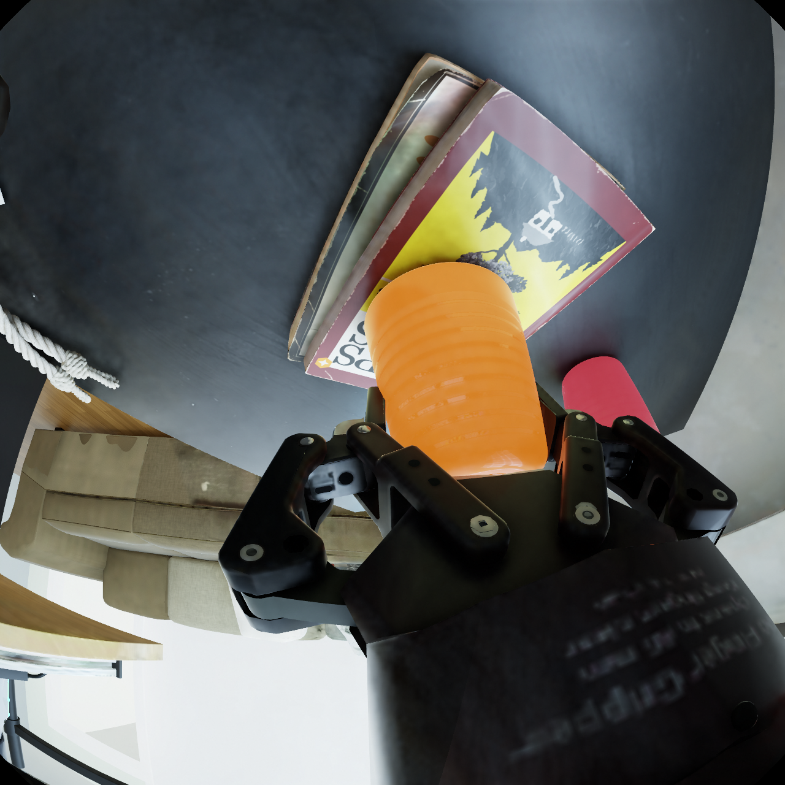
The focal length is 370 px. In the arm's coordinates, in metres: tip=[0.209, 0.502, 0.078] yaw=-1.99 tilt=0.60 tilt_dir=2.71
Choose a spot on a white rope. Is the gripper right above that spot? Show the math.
White rope: pixel (59, 378)
Where the gripper would land: (441, 333)
Error right in the picture ≈ -0.310 m
Error up in the picture ≈ -0.037 m
Picture right, in the arm's axes = (cos(yaw), sin(yaw)) = (cos(-1.99), sin(-1.99)) = (-0.407, -0.913)
Picture up, in the arm's axes = (-sin(yaw), cos(yaw)) = (0.913, -0.407)
Move = error right × picture right + error up × picture up = -0.310 × (-0.407, -0.913) + (-0.037) × (0.913, -0.407) = (0.092, 0.298) m
Target = tip + move = (0.209, 0.502) + (0.092, 0.298) = (0.301, 0.800) m
Length of the move = √(0.092² + 0.298²) = 0.312 m
Lined up (within 0.02 m)? 0.312 ≥ 0.02, so no
